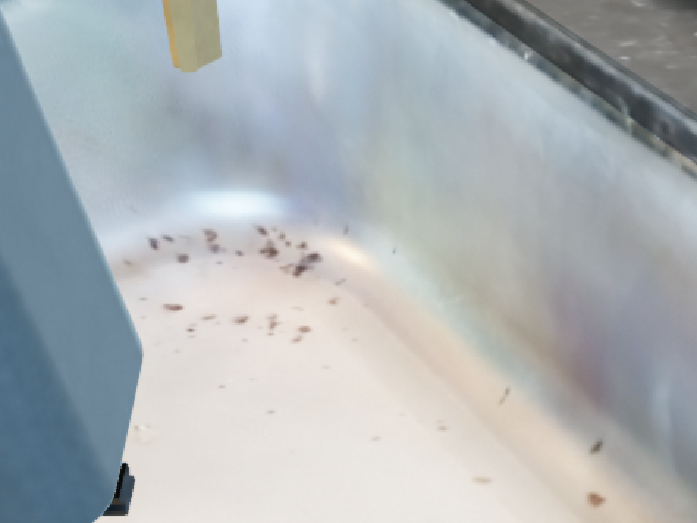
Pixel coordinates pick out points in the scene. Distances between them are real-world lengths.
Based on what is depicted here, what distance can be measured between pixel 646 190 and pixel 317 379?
6.97 inches

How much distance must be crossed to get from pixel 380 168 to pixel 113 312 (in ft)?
2.30

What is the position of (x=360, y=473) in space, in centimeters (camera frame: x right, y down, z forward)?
(0.4, 7.9, 111.5)

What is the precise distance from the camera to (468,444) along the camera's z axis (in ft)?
3.71

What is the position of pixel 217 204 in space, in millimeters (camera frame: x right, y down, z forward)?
(-53, -23, 1216)

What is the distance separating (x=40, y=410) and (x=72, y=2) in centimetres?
70.0

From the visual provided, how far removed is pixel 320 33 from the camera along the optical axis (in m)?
1.17

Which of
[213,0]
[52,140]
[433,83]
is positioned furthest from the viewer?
[433,83]

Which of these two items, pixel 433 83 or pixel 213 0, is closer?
pixel 213 0

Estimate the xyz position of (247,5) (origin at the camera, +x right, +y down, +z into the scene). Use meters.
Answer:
(-0.039, -0.100, 1.170)

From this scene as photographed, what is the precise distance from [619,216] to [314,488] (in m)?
0.15

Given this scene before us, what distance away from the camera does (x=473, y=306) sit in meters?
1.16

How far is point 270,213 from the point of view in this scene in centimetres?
121.7

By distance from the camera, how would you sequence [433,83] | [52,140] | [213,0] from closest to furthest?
[52,140]
[213,0]
[433,83]

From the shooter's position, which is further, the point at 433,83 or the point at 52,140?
the point at 433,83

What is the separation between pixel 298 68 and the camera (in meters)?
1.18

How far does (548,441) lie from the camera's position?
112.2 centimetres

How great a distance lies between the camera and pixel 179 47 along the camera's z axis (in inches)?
26.80

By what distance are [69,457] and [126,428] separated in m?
0.02

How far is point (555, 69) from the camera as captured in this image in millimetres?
1070

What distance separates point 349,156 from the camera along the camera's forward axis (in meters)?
1.19

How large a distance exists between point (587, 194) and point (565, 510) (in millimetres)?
119
